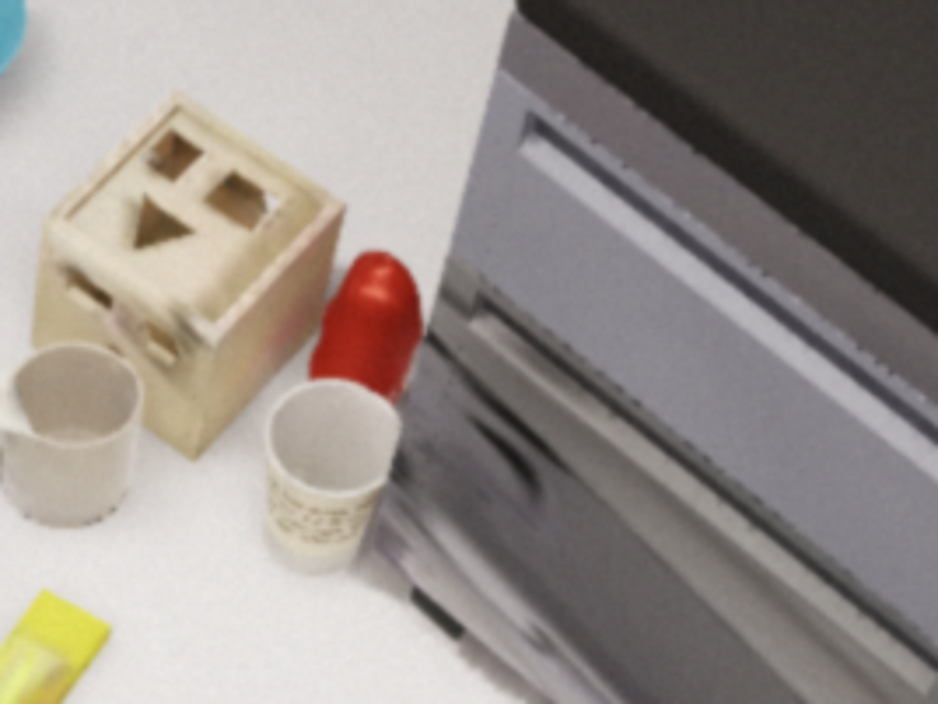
how wide would u say the mug at pixel <61, 457> is
(in centimetres) 12 centimetres
What is the depth value of the mug at pixel <61, 457>? (in centimetres) 191 centimetres
How distant is the mug at pixel <61, 457> from the wooden shape sorter box at pixel <169, 352>? (in centimetres) 18 centimetres
